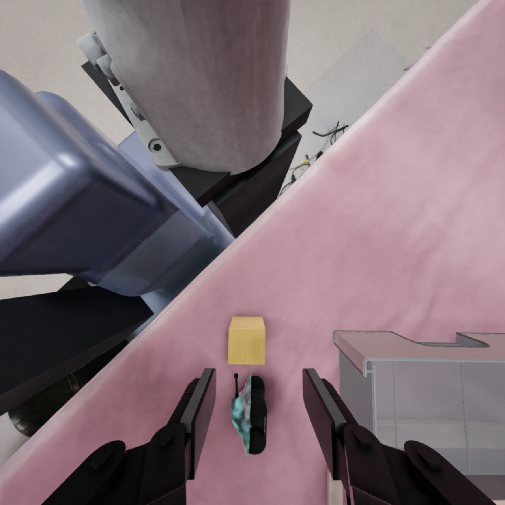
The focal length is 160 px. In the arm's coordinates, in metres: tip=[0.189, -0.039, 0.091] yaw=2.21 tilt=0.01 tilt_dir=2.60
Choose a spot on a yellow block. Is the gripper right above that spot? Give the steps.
Yellow block: pixel (243, 337)
Spot straight below the gripper: (256, 346)
Offset right in the image: about -0.013 m
Offset up in the image: about 0.008 m
Image right, in the arm's axes = (cos(yaw), sin(yaw)) = (cos(2.21), sin(2.21)) = (-0.597, 0.803)
Image up, in the arm's axes = (-sin(yaw), cos(yaw)) = (-0.803, -0.597)
Move = offset right * image right + offset up * image up = -0.013 * (-0.597, 0.803) + 0.008 * (-0.803, -0.597) = (0.001, -0.015) m
Goal = tip + move = (0.189, -0.039) + (0.001, -0.015) = (0.190, -0.054) m
Distance to move = sqrt(0.001^2 + (-0.015)^2) = 0.015 m
Lined up (within 0.02 m)? 0.015 < 0.02, so yes
